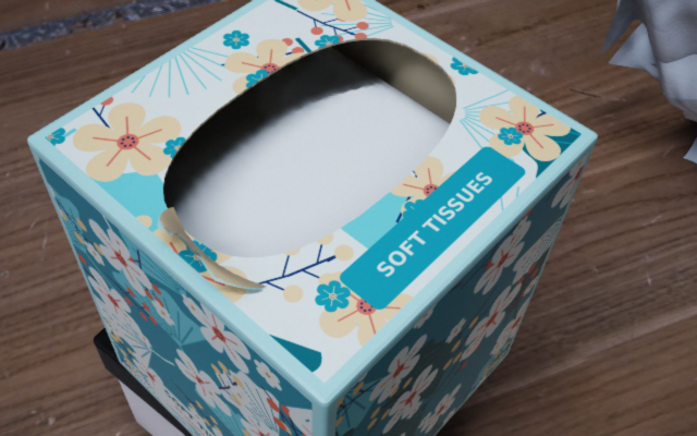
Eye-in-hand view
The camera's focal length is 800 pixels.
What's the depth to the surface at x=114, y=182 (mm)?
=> I'd say 205mm.
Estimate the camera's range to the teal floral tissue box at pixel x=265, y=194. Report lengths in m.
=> I'd estimate 0.236m.
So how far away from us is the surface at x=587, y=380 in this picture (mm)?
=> About 411mm from the camera.
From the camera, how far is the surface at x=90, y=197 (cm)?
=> 20.2cm from the camera.
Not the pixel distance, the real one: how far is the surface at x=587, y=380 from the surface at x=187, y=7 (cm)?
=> Around 37.9cm.
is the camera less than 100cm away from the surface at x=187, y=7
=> Yes.
